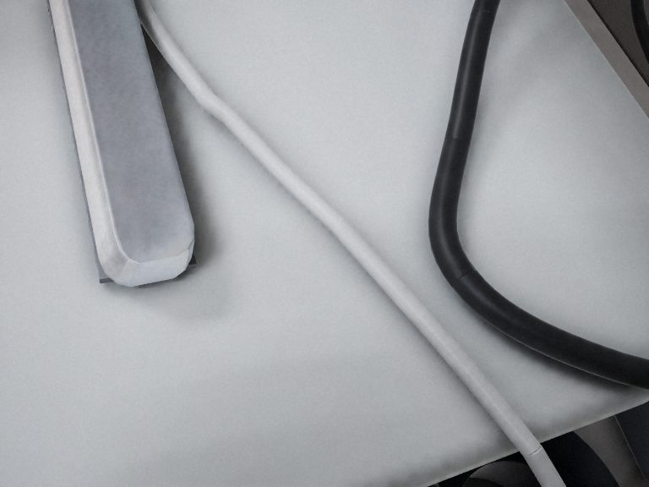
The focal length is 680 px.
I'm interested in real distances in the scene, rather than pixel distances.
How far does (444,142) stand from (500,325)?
44 mm

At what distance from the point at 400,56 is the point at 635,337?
0.085 meters

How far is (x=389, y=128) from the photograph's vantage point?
155mm

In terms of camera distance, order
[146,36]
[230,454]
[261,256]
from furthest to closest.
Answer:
1. [146,36]
2. [261,256]
3. [230,454]

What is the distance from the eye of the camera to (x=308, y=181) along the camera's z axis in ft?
0.465

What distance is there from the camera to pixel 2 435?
10.3 centimetres

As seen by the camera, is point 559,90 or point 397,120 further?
point 559,90

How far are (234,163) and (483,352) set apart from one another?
6.2 centimetres

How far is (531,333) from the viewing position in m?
0.129

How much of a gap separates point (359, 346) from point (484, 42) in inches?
3.16

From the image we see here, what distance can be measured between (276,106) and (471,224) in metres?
0.050

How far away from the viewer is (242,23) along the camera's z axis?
0.161 m

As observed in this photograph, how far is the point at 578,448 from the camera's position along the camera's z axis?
6.75 inches

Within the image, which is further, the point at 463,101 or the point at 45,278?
the point at 463,101

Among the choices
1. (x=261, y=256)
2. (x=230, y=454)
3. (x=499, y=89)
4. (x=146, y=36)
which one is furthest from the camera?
(x=499, y=89)

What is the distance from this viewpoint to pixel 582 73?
0.184 metres

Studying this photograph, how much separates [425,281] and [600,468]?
0.252ft

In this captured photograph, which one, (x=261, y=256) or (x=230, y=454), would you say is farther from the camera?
(x=261, y=256)

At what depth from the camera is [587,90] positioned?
180mm

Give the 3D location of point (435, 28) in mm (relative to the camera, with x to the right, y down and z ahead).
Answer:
(29, -56, 178)

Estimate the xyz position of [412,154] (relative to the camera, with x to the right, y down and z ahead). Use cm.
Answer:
(2.0, -2.0, 15.3)

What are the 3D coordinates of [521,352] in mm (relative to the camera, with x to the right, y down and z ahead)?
(38, 21, 133)

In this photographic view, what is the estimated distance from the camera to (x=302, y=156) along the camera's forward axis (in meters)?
0.145
